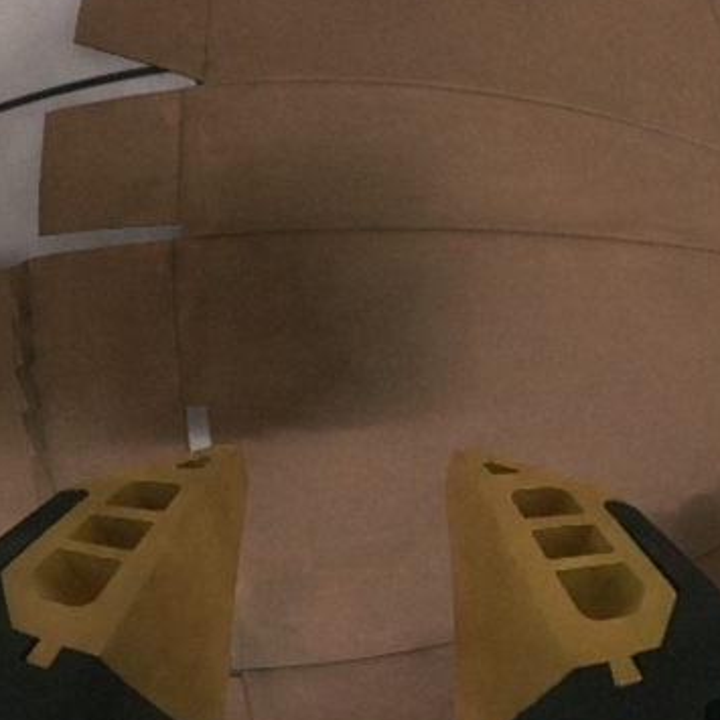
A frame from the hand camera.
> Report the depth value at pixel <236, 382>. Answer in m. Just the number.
0.13
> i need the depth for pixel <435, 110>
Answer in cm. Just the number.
13
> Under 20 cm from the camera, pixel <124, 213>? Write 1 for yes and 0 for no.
1
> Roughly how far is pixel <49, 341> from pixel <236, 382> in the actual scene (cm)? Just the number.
6
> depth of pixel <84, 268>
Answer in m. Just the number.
0.12
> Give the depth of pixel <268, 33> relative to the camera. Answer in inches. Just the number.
5
